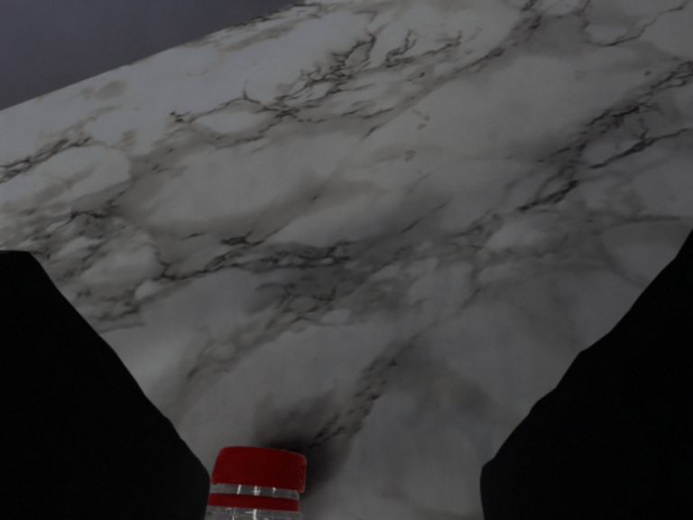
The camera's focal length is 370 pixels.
fingertip move to the red bottle cap at (230, 469) = left by 3.6 cm; down by 2.1 cm; forward by 4.0 cm
fingertip move to the spot at (298, 213) = left by 2.5 cm; up by 7.6 cm; forward by 11.2 cm
fingertip move to the spot at (412, 116) = right by 3.9 cm; up by 13.5 cm; forward by 12.2 cm
the spot at (481, 455) distance from lens = 13.4 cm
the spot at (481, 455) horizontal side vs hand = right
